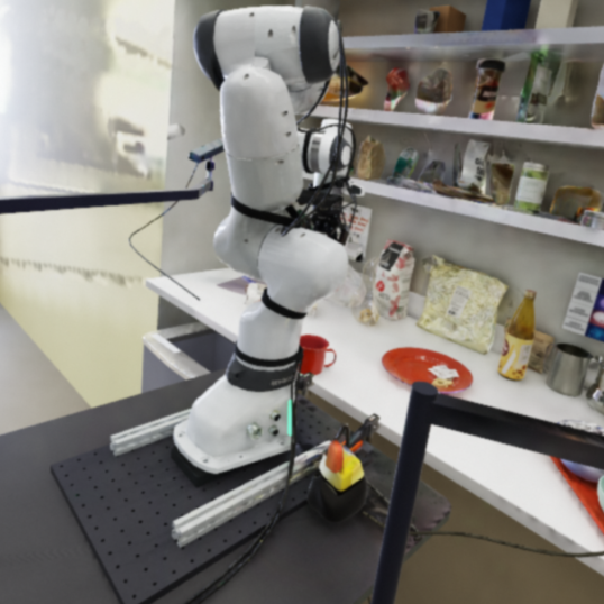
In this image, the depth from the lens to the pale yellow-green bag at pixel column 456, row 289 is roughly 1551 mm.
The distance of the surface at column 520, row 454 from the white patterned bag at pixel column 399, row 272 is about 762 mm.
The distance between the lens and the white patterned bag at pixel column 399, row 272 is 1616 mm.
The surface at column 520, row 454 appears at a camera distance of 1010 mm.
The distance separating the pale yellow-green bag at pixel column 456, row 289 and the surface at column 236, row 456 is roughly 1029 mm.
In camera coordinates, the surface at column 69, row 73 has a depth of 2219 mm.
